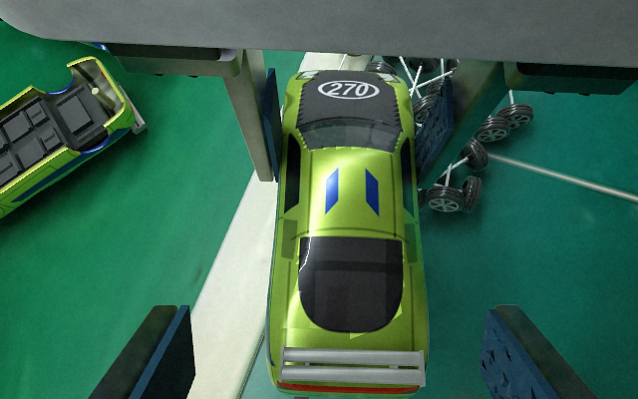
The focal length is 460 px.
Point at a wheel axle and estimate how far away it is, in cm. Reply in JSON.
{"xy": [436, 201], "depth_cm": 25.3}
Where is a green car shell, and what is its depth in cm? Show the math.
Location: (58, 125)
Endpoints: (23, 90), (73, 170)
Span in pixels = sqrt((73 - 23)^2 + (170 - 90)^2) = 94 px
True span: about 5.8 cm
Distance from the camera = focal length * true span / span in pixels = 460 * 5.8 / 94 = 28.4 cm
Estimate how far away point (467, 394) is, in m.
0.237
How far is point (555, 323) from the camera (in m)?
0.245
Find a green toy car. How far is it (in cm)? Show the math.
Location: (353, 176)
Endpoints: (274, 234), (420, 234)
Span in pixels = 420 - 274 = 146 px
True span: about 5.1 cm
Distance from the camera = focal length * true span / span in pixels = 460 * 5.1 / 146 = 16.1 cm
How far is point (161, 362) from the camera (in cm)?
9.1
